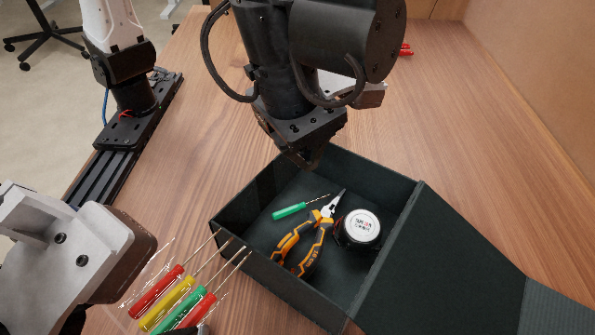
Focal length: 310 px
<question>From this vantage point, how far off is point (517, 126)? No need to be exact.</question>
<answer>60 centimetres.</answer>
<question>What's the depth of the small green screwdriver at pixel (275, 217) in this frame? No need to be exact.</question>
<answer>44 centimetres.</answer>
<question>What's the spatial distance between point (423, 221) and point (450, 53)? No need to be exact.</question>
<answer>61 centimetres.</answer>
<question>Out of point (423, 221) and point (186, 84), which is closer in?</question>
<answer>Point (423, 221).</answer>
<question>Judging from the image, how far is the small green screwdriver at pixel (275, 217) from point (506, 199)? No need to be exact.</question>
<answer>35 centimetres.</answer>
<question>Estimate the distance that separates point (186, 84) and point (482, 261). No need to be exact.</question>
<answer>63 centimetres.</answer>
